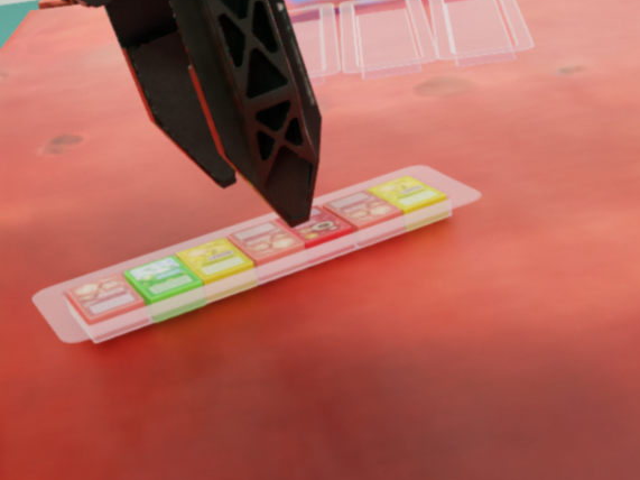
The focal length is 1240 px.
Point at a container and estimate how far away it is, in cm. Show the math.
Pixel: (121, 300)
Edges: (48, 323), (463, 184)
Apparent size = sqrt((463 - 48)**2 + (323 - 184)**2) = 438 px
Actual size ~ 13.7 cm
Depth = focal length * actual size / apparent size = 1240 * 13.7 / 438 = 38.8 cm
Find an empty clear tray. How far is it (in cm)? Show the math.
Pixel: (458, 37)
Edges: (432, 30), (522, 17)
Apparent size = sqrt((522 - 432)**2 + (30 - 17)**2) = 91 px
Actual size ~ 4.3 cm
Depth = focal length * actual size / apparent size = 1240 * 4.3 / 91 = 58.6 cm
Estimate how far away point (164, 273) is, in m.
0.37
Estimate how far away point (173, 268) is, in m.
0.37
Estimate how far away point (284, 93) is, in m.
0.32
